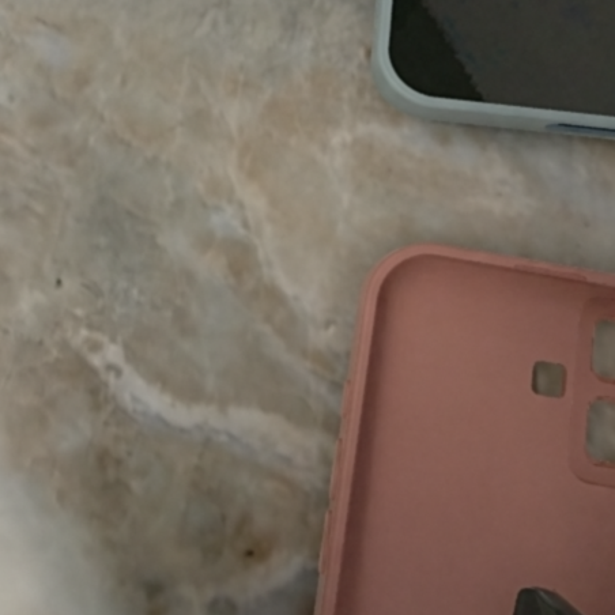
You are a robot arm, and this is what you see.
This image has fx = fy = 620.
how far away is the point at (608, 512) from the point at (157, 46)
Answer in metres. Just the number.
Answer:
0.144
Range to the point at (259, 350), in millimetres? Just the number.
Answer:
145
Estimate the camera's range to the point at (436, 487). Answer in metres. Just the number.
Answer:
0.146
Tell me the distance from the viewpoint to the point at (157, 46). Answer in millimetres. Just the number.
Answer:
143
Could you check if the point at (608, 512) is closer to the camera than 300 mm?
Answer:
yes
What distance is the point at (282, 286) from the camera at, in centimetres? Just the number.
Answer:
14.6
